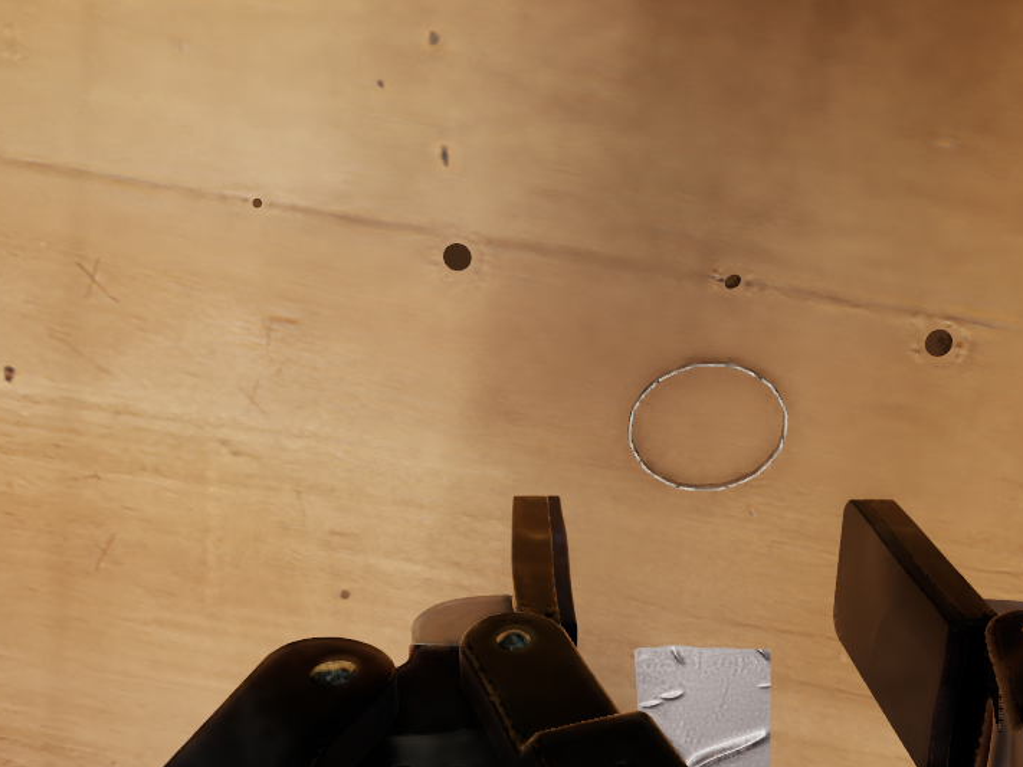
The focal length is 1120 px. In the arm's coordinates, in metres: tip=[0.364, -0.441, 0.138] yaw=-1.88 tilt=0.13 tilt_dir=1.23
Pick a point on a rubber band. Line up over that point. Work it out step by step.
Rubber band: pixel (784, 416)
Where the gripper would land: (659, 268)
Gap right in the image ≈ 0.043 m
Gap up in the image ≈ -0.047 m
Image right, in the arm's axes = (cos(yaw), sin(yaw)) = (cos(-1.88), sin(-1.88)) = (-0.304, -0.953)
Image up, in the arm's axes = (-sin(yaw), cos(yaw)) = (0.953, -0.304)
Move = gap right × image right + gap up × image up = 0.043 × (-0.304, -0.953) + (-0.047) × (0.953, -0.304) = (-0.058, -0.027) m
Target = tip + move = (0.364, -0.441) + (-0.058, -0.027) = (0.306, -0.468) m
Length of the move = √((-0.058)² + (-0.027)²) = 0.064 m
Lined up to begin with (within 0.02 m)? 0.064 ≥ 0.02, so no
